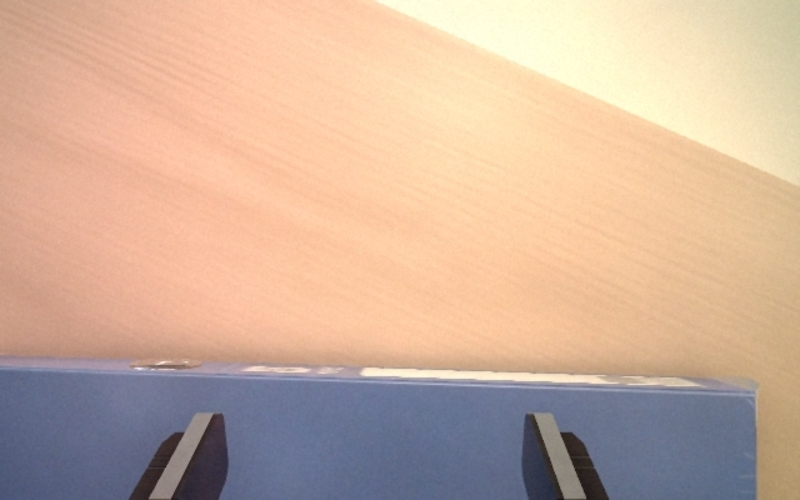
1. In the end effector frame, what up/down move lines me up with point <780, 140>?
a. up 4.2 centimeters
b. down 4.2 centimeters
a.
2. how much the gripper must go left-right, up-down and front-back for touching point <709, 13>?
a. right 22.7 centimeters, up 12.7 centimeters, forward 31.6 centimeters
b. left 22.7 centimeters, down 12.7 centimeters, forward 31.6 centimeters
c. left 22.7 centimeters, up 12.7 centimeters, forward 31.6 centimeters
d. right 22.7 centimeters, down 12.7 centimeters, forward 31.6 centimeters
a.
3. Point <780, 140>, left or right of the fingertips, and how much?
a. right 27.4 centimeters
b. left 27.4 centimeters
a.
4. How much more must the gripper move forward for its fingers to be level with point <780, 140>?
a. 57.5 centimeters
b. 28.1 centimeters
b.
